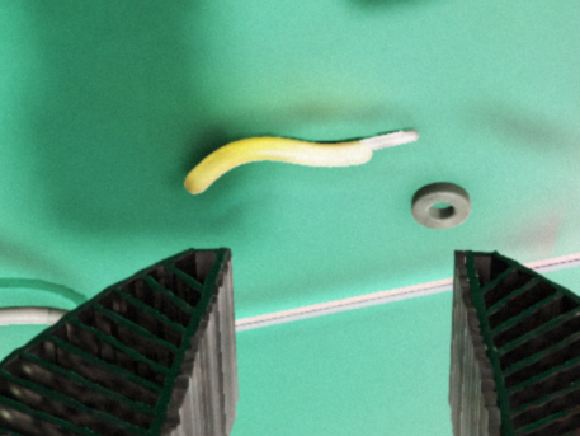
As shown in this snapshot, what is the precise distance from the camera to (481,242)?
31.5 cm

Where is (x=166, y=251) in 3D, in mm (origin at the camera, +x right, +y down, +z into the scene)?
(-36, 9, 325)

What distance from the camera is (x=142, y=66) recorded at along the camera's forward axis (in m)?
0.269

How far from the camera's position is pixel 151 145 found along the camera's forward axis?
11.45 inches

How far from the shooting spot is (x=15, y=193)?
0.309m

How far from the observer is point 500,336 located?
0.136 m

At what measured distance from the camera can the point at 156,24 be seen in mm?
259

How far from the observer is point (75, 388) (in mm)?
131

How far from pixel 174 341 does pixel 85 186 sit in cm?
17.2

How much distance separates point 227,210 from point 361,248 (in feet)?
0.135

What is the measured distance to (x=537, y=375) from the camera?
12.7cm

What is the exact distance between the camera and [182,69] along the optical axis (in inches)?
10.60

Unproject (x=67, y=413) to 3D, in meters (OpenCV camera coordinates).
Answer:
(-0.025, 0.022, 0.127)

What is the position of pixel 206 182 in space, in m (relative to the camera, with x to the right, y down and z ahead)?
(-0.022, -0.010, 0.292)
